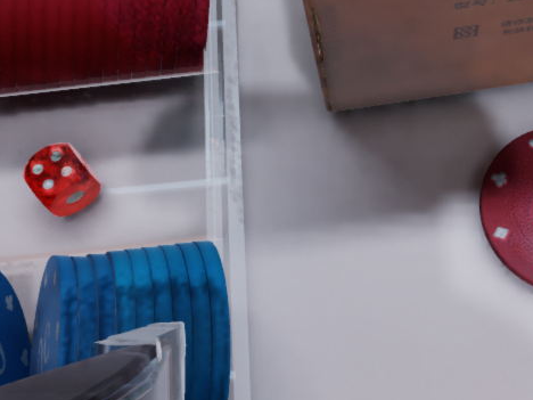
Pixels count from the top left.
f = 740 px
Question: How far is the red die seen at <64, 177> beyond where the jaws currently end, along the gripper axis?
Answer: Roughly 8.2 cm.

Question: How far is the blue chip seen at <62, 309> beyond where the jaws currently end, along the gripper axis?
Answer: Roughly 4.5 cm.

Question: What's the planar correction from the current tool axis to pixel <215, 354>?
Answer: Left: 3.0 cm; down: 1.4 cm.

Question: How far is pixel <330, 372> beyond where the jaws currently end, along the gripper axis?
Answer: Roughly 7.0 cm.

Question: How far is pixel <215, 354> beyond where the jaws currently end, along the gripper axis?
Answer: Roughly 3.8 cm.

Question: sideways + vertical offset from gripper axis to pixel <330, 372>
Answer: Left: 1.3 cm; down: 3.3 cm.

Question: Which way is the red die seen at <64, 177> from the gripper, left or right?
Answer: left

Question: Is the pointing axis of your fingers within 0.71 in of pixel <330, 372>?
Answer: No.

